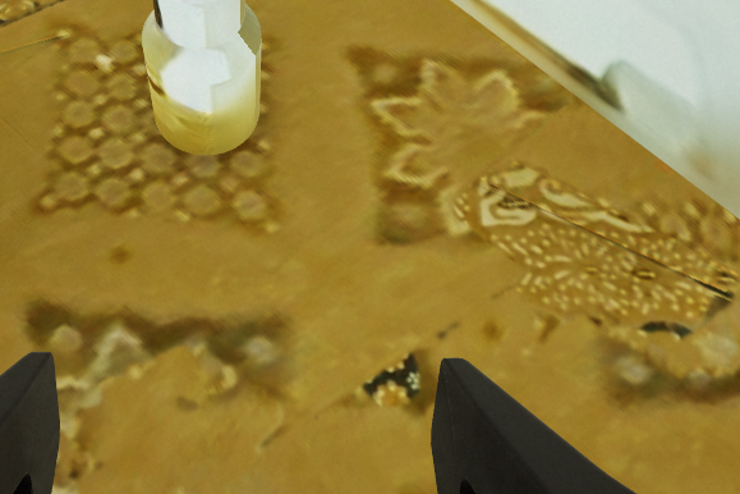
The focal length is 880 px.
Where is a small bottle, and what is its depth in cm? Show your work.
Location: (210, 91)
Opposite edges: (149, 84), (260, 77)
Apparent size = sqrt((260 - 149)^2 + (84 - 77)^2) = 111 px
Real size: about 3.1 cm
Depth = focal length * real size / apparent size = 880 * 3.1 / 111 = 24.6 cm
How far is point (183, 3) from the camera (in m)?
0.211
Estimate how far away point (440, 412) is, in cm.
11.1
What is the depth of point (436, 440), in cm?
11.3
